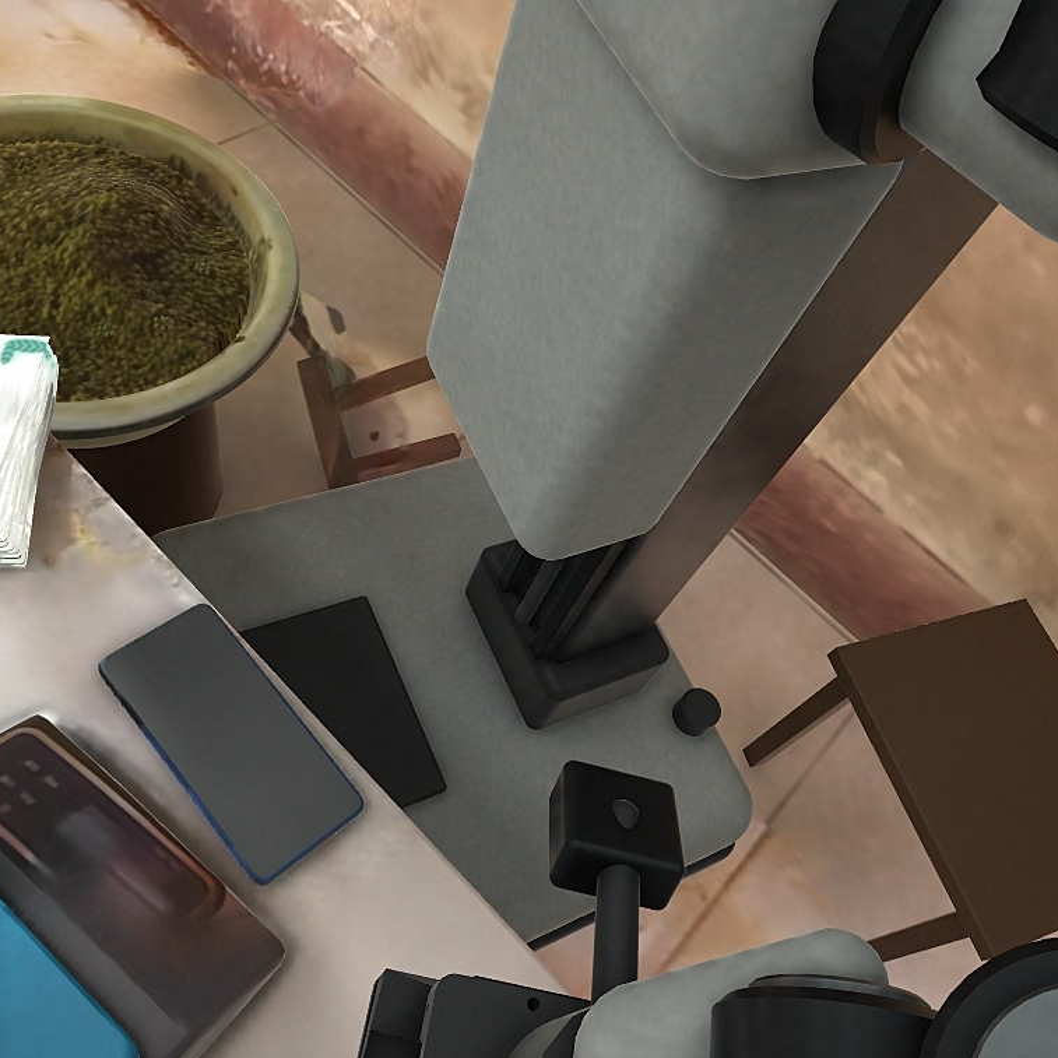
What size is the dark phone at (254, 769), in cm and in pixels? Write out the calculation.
True size ≈ 16.8 cm
Endpoints: (150, 630), (314, 849)
Size in pixels = sqrt((314 - 150)^2 + (849 - 630)^2) = 274 px
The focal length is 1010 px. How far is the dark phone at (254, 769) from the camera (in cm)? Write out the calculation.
Distance = focal length * true size / size in pixels = 1010 * 16.8 / 274 = 61.9 cm
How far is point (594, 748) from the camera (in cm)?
93.4
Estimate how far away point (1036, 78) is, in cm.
24.1
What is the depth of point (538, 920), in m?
0.856
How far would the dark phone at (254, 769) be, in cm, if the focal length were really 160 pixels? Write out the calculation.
Distance = focal length * true size / size in pixels = 160 * 16.8 / 274 = 9.8 cm
